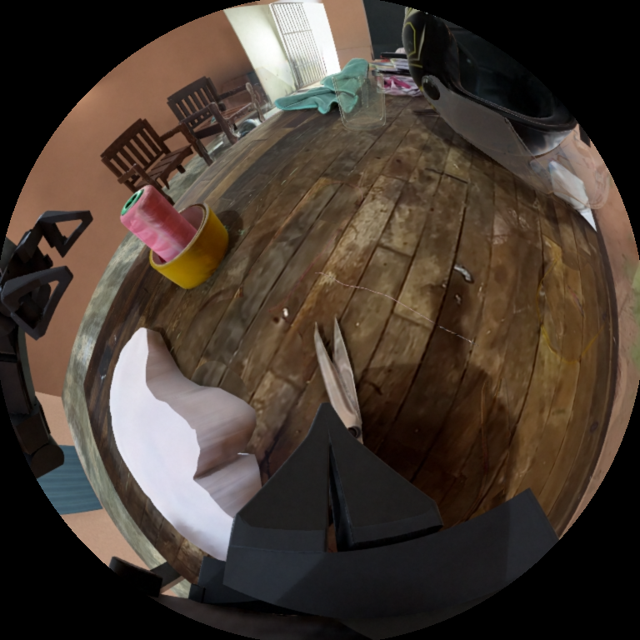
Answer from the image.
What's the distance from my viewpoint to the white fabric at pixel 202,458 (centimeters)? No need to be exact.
12 cm.

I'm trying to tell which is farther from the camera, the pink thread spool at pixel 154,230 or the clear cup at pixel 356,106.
The clear cup.

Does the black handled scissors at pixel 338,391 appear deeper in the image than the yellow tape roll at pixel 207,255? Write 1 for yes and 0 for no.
0

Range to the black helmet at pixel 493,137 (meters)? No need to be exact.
0.14 m.

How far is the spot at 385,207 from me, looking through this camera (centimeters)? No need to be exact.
21 cm.

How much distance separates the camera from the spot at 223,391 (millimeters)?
178 mm.

